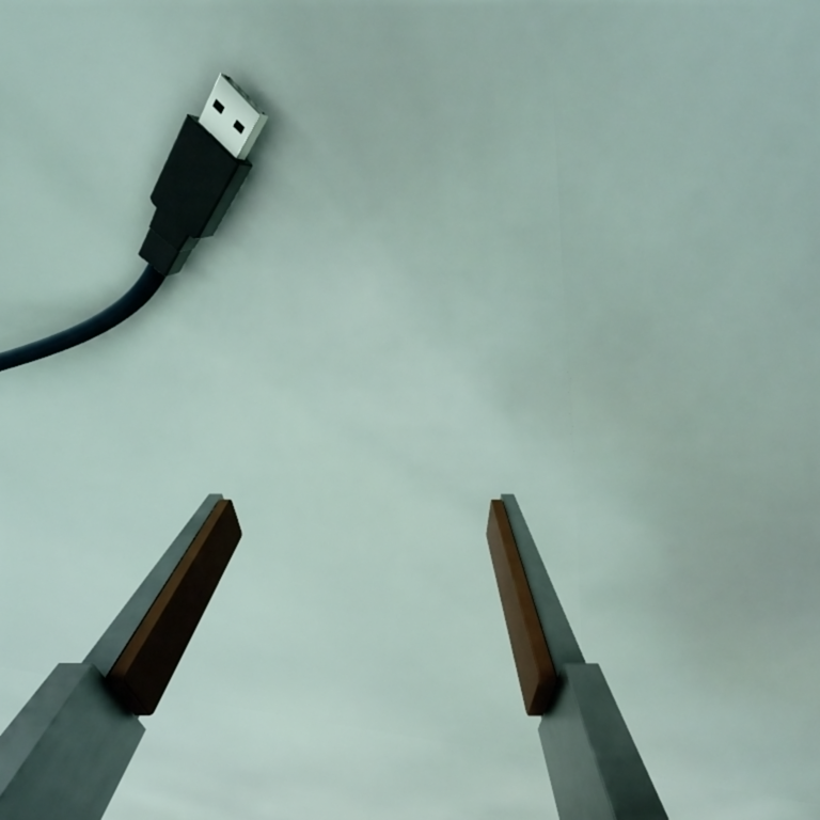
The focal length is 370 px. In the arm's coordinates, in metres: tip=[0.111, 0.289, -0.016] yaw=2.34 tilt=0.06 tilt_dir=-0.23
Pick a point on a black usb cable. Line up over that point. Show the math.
Black usb cable: pixel (47, 349)
Going straight down, the gripper lands at: (381, 425)
Gap right in the image ~ -0.111 m
Gap up in the image ~ 0.036 m
Image right, in the arm's axes = (cos(yaw), sin(yaw)) = (cos(2.34), sin(2.34)) = (-0.696, 0.718)
Image up, in the arm's axes = (-sin(yaw), cos(yaw)) = (-0.718, -0.696)
Move = gap right * image right + gap up * image up = -0.111 * (-0.696, 0.718) + 0.036 * (-0.718, -0.696) = (0.051, -0.105) m
Goal = tip + move = (0.111, 0.289) + (0.051, -0.105) = (0.162, 0.184) m
Distance to move = sqrt(0.051**2 + (-0.105)**2) = 0.117 m
Already lined up (within 0.02 m)? 0.117 >= 0.02, so no
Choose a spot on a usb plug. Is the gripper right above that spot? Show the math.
Usb plug: pixel (234, 125)
Going straight down, the gripper lands at: (381, 425)
Gap right in the image ~ -0.033 m
Gap up in the image ~ 0.097 m
Image right, in the arm's axes = (cos(yaw), sin(yaw)) = (cos(2.34), sin(2.34)) = (-0.696, 0.718)
Image up, in the arm's axes = (-sin(yaw), cos(yaw)) = (-0.718, -0.696)
Move = gap right * image right + gap up * image up = -0.033 * (-0.696, 0.718) + 0.097 * (-0.718, -0.696) = (-0.047, -0.091) m
Goal = tip + move = (0.111, 0.289) + (-0.047, -0.091) = (0.064, 0.198) m
Distance to move = sqrt((-0.047)**2 + (-0.091)**2) = 0.102 m
Lined up (within 0.02 m)? 0.102 >= 0.02, so no
